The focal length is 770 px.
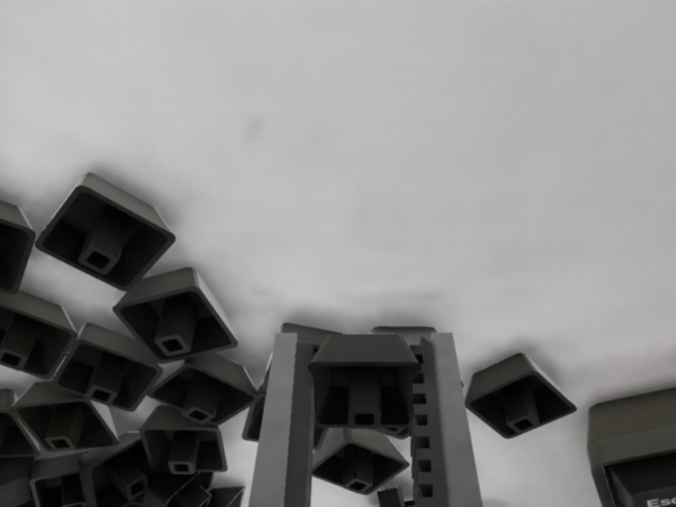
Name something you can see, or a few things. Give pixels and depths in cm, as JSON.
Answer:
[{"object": "loose black keycap", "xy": [92, 419], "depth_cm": 18.0}]

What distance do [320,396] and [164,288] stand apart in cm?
3.6

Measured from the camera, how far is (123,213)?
0.14 metres

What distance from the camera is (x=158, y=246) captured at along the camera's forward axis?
13.6 cm

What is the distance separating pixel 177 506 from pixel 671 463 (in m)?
0.12

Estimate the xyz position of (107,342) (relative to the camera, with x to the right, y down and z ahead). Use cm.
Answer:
(-4.6, 1.8, 15.6)

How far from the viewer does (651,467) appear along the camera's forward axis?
0.16 m

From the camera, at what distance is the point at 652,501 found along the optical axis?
165mm

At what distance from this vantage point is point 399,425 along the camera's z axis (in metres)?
0.14

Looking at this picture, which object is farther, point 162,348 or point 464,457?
point 162,348

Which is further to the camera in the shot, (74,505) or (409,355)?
(74,505)

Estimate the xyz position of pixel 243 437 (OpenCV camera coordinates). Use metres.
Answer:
(-0.021, 0.042, 0.175)

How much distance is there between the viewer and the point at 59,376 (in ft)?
0.53

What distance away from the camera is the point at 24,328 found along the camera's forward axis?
0.15 meters

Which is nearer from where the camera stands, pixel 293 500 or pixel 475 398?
pixel 293 500

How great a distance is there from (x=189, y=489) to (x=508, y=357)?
8.5 cm

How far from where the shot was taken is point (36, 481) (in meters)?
0.19

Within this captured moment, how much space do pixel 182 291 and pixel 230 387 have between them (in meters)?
0.04
